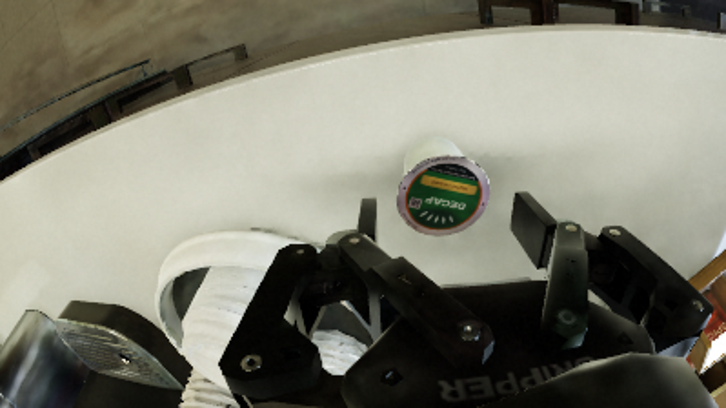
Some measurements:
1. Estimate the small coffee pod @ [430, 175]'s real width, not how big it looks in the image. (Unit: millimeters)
53
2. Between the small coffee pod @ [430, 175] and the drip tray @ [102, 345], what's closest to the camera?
small coffee pod
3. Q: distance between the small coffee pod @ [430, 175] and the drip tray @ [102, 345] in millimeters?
423
